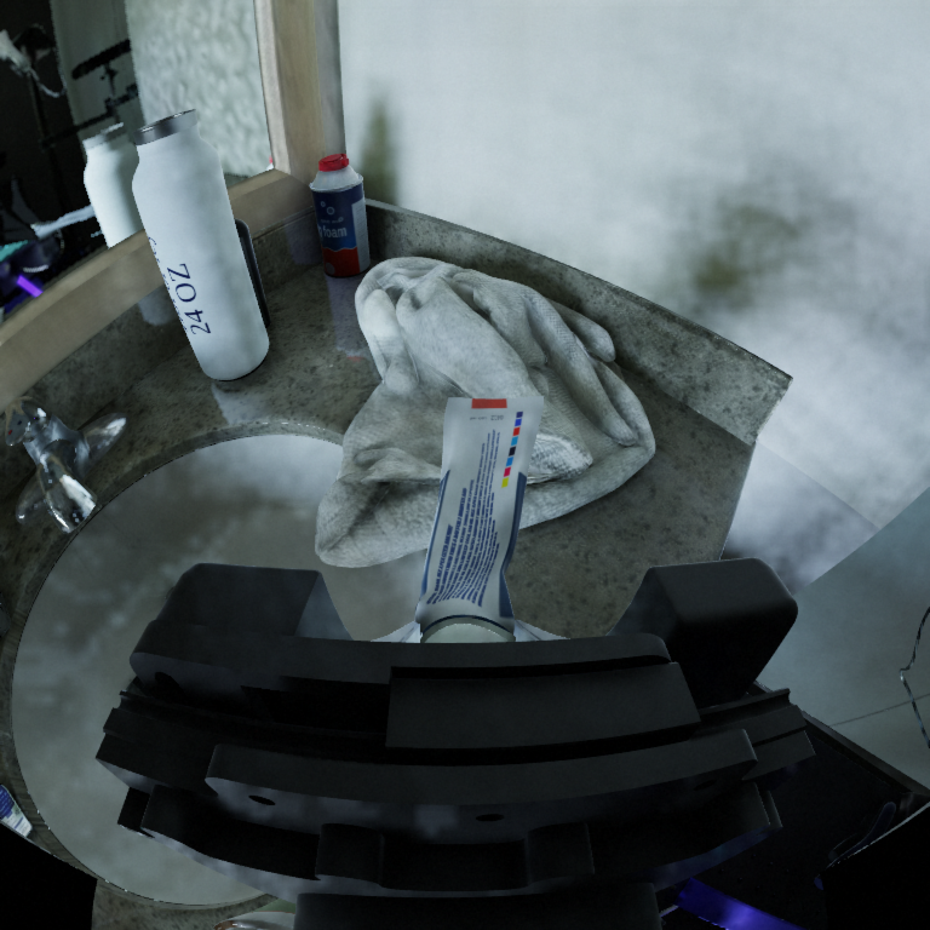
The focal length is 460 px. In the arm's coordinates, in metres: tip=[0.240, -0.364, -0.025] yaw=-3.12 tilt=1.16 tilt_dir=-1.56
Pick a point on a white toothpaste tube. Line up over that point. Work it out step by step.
White toothpaste tube: at (480, 589)
Going straight down, the gripper lands at: (462, 637)
Error right in the image ~ 0.005 m
Error up in the image ~ 0.012 m
Image right, in the arm's axes = (cos(yaw), sin(yaw)) = (cos(-3.12), sin(-3.12)) = (-1.000, -0.022)
Image up, in the arm's axes = (-sin(yaw), cos(yaw)) = (0.022, -1.000)
Move = error right * image right + error up * image up = 0.005 * (-1.000, -0.022) + 0.012 * (0.022, -1.000) = (-0.005, -0.012) m
Goal = tip + move = (0.240, -0.364) + (-0.005, -0.012) = (0.235, -0.376) m
Length of the move = sqrt((-0.005)**2 + (-0.012)**2) = 0.013 m
Lined up already (within 0.02 m)? 0.013 < 0.02, so yes
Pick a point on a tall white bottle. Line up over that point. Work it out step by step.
Tall white bottle: at (214, 310)
Going straight down, the gripper lands at: (462, 637)
Error right in the image ~ -0.204 m
Error up in the image ~ 0.255 m
Image right, in the arm's axes = (cos(yaw), sin(yaw)) = (cos(-3.12), sin(-3.12)) = (-1.000, -0.022)
Image up, in the arm's axes = (-sin(yaw), cos(yaw)) = (0.022, -1.000)
Move = error right * image right + error up * image up = -0.204 * (-1.000, -0.022) + 0.255 * (0.022, -1.000) = (0.210, -0.251) m
Goal = tip + move = (0.240, -0.364) + (0.210, -0.251) = (0.450, -0.615) m
Length of the move = sqrt(0.210**2 + (-0.251)**2) = 0.327 m
Lined up already (within 0.02 m)? 0.327 >= 0.02, so no
